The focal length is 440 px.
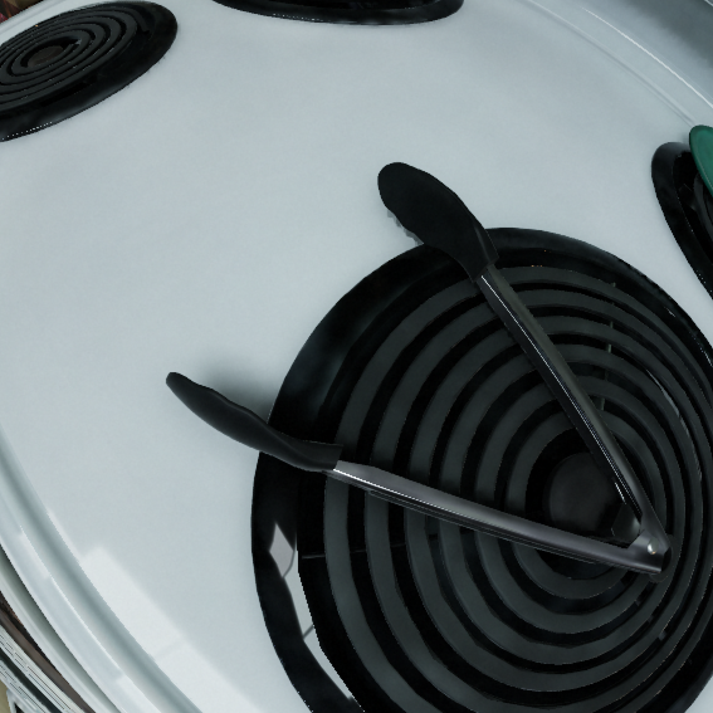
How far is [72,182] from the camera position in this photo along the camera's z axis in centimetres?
17.4

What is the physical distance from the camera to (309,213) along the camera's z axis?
0.597 feet

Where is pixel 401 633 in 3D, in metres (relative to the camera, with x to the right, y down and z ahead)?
(0.015, 0.083, 0.114)

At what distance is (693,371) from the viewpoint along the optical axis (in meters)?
0.166

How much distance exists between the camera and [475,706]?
4.17 inches

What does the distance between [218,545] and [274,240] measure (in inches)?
4.67

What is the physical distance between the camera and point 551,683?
0.362 feet

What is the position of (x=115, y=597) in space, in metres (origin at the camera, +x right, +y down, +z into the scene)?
(-0.077, 0.080, 0.113)

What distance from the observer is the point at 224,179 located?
184mm

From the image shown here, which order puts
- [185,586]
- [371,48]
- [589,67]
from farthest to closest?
1. [589,67]
2. [371,48]
3. [185,586]

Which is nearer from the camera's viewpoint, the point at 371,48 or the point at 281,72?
the point at 281,72

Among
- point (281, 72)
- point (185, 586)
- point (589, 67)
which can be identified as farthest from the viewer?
point (589, 67)

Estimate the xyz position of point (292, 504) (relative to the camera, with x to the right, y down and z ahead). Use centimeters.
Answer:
(-1.9, 4.6, 13.0)

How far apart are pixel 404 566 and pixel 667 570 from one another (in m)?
0.103

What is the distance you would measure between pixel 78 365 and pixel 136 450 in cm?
4.2

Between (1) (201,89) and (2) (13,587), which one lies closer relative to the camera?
(2) (13,587)

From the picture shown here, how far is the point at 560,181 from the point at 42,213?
271 millimetres

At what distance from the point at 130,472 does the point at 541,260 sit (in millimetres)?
191

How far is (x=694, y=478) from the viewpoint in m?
0.144

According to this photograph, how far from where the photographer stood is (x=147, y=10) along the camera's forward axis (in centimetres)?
23.2

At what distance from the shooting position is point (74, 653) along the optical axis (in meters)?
0.098

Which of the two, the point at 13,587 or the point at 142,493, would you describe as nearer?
the point at 142,493

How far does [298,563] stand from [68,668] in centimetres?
14.8
